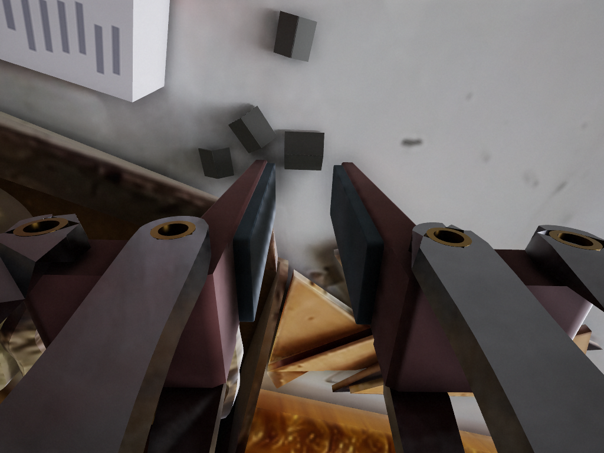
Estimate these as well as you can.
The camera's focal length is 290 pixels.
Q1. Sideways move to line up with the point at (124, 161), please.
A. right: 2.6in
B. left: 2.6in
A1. B. left: 2.6in

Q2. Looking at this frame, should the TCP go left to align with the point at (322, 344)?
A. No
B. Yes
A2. A. No

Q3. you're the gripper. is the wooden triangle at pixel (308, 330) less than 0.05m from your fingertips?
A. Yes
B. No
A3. B. No

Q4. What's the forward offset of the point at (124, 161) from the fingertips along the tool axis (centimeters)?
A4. 0.6cm

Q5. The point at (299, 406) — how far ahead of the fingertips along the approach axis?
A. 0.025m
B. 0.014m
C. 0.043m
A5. A. 0.025m

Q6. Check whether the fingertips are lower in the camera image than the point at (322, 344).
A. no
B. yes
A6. A. no

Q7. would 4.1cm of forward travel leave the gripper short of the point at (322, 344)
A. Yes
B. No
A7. B. No

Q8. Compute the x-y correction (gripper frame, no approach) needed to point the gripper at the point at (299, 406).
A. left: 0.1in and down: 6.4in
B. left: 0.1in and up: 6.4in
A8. A. left: 0.1in and down: 6.4in

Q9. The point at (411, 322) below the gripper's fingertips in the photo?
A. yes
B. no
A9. A. yes

